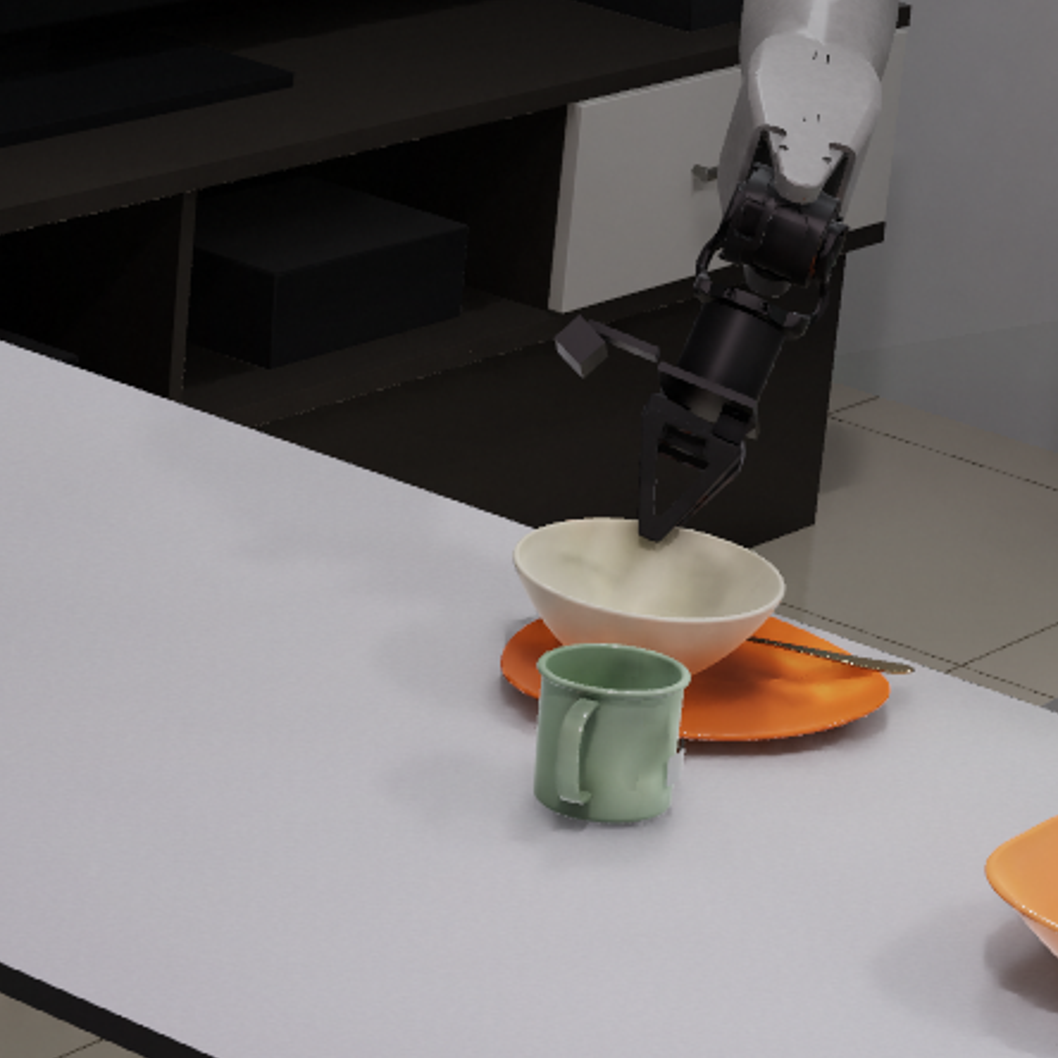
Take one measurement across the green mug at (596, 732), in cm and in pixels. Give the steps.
Actual span ≈ 8.2 cm
Edge pixels: (536, 731), (678, 734)
Apparent span = √((678 − 536)² + (734 − 731)²) = 142 px
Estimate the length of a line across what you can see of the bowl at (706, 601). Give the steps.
Actual span ≈ 16.0 cm
Edge pixels: (512, 561), (767, 618)
Apparent span = √((767 − 512)² + (618 − 561)²) = 261 px
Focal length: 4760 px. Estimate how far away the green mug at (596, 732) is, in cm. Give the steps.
Depth = focal length × actual span / apparent span = 4760 × 8.2 / 142 = 274.9 cm
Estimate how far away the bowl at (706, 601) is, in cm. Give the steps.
Depth = focal length × actual span / apparent span = 4760 × 16.0 / 261 = 291.8 cm
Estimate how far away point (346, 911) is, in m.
2.570
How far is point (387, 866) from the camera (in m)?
2.633
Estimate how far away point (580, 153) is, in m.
4.882
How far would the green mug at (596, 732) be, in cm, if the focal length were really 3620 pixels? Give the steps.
Depth = focal length × actual span / apparent span = 3620 × 8.2 / 142 = 209.0 cm
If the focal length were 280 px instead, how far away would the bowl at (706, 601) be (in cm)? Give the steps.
Depth = focal length × actual span / apparent span = 280 × 16.0 / 261 = 17.2 cm
